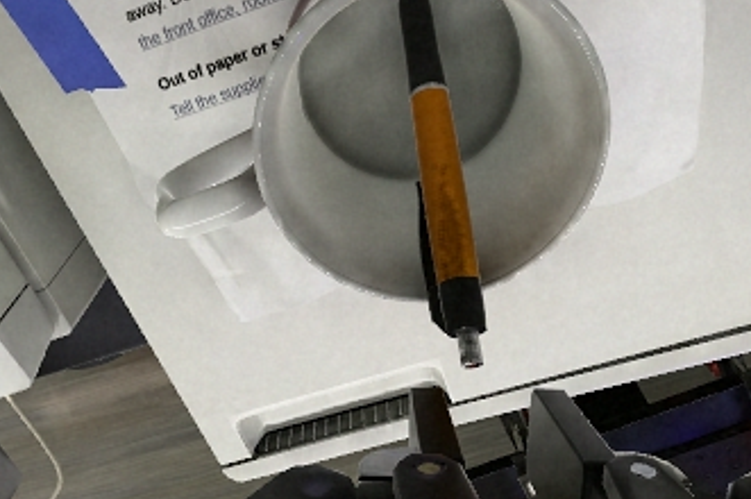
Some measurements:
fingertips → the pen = 54 millimetres
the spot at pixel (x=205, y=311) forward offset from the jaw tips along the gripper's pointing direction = 156 millimetres
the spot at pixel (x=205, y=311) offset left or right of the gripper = left 95 millimetres
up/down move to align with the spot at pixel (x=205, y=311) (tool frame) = down 17 millimetres
